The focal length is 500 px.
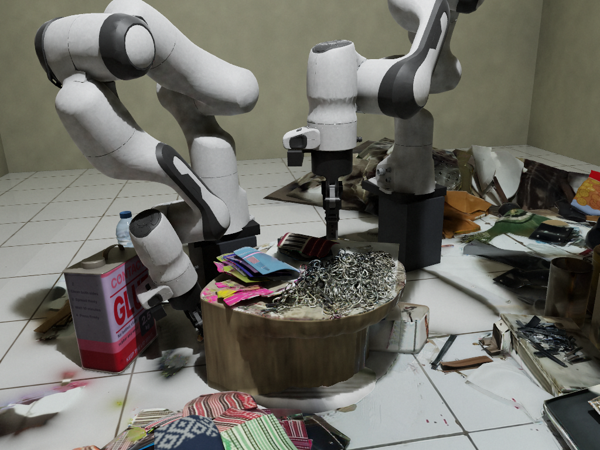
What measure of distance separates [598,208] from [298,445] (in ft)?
5.221

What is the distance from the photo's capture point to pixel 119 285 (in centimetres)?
104.6

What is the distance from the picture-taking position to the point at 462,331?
1.189m

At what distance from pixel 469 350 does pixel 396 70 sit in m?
0.645

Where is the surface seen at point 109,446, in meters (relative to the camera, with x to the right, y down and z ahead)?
(-0.326, 0.379, 0.855)

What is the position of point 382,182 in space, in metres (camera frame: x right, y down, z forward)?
(0.256, -0.132, 1.554)

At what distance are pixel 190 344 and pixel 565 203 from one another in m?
1.600

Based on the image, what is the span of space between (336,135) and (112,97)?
0.387 m

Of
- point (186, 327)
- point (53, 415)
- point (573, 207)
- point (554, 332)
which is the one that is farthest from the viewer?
point (573, 207)

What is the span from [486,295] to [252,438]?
0.870m

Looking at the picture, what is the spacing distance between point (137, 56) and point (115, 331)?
56.1 cm

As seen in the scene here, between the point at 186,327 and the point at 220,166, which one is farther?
the point at 186,327

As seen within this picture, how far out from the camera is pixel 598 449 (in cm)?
76.1

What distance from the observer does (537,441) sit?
0.851 meters

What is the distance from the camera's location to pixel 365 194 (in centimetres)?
211.2

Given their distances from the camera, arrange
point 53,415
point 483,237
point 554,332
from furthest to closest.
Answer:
1. point 483,237
2. point 554,332
3. point 53,415

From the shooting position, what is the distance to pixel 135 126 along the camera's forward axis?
2.946 ft

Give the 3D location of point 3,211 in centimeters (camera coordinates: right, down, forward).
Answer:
(-135.4, -6.0, 228.5)

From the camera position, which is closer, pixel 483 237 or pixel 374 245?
pixel 374 245

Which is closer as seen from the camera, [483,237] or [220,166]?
[220,166]

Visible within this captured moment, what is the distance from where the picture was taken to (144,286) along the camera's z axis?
1.063 metres

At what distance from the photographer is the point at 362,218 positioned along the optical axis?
6.636 ft

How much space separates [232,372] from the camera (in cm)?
96.6
